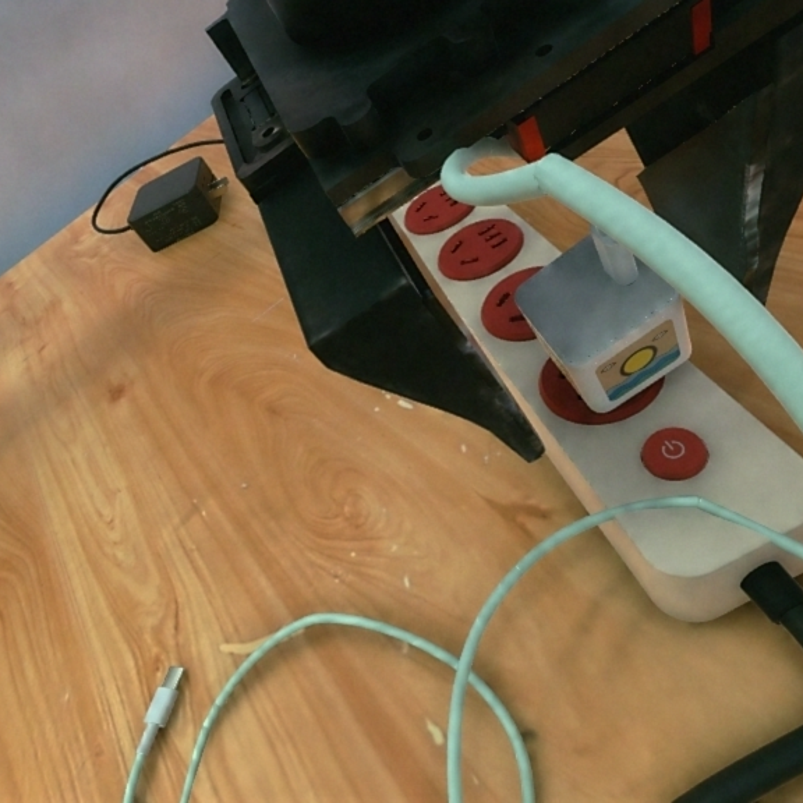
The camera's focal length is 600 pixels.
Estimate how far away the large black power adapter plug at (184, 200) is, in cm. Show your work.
Actual span ≈ 8.2 cm
Opposite edges: (129, 228), (227, 179)
Span in the image = √((227 - 129)² + (228 - 179)²) = 110 px
Distance = focal length · actual span / span in the image = 600 · 8.2 / 110 = 44.7 cm
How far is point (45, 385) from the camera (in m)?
0.404
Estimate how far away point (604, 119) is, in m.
0.091
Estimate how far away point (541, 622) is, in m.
0.176
